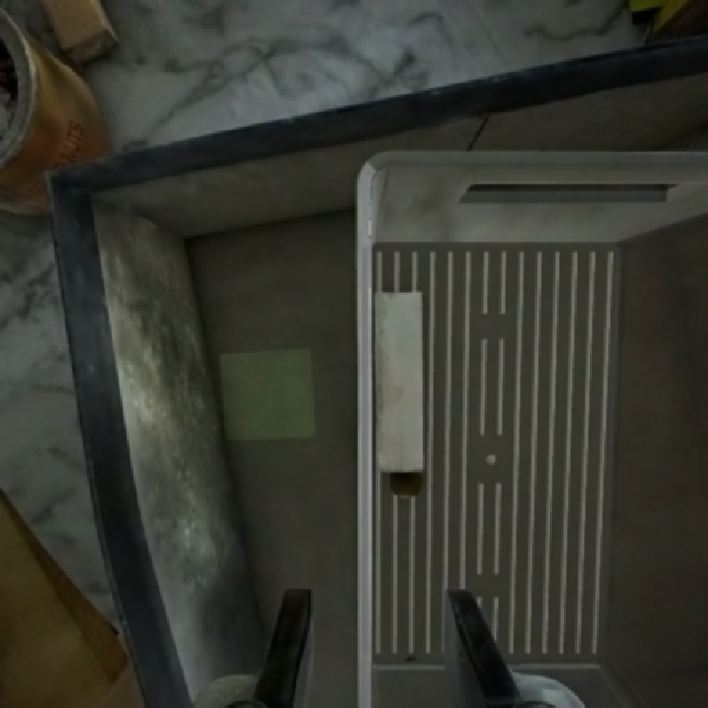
Question: how far is point <304, 100> from the tan block at <89, 36> in real life
Answer: 0.111 m.

Question: how far is the white rectangular block at <404, 407> from point <289, 105> in real life
Answer: 0.174 m.

Question: how far is point <480, 125> from point <400, 437> in real life
Answer: 0.150 m.

Question: how far is point <387, 25> from point <346, 585> in real life
Answer: 0.312 m.

Question: Depth of the tan block at <89, 36> from the viewer?
Answer: 0.239 m.

